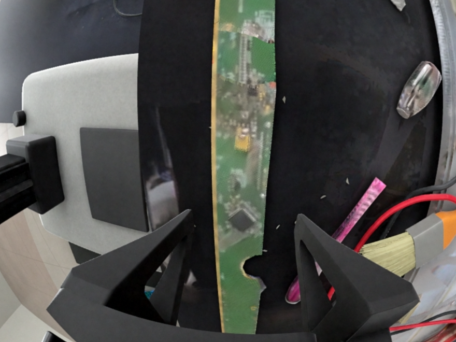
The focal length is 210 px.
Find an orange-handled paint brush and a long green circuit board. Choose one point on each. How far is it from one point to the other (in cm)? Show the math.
Orange-handled paint brush: at (404, 256), depth ≈ 9.4 cm
Long green circuit board: at (248, 71), depth ≈ 10.5 cm
Offset in the image plane ≈ 14.3 cm
Depth offset = 10.5 - 9.4 = 1.1 cm
Straight-line distance = √(offset in the image plane² + depth offset²) = √(14.3² + 1.1²) = 14.3 cm
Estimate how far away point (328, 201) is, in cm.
12.4
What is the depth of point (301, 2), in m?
0.094
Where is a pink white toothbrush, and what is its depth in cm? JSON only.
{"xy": [367, 202], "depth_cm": 11.1}
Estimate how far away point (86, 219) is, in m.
0.379
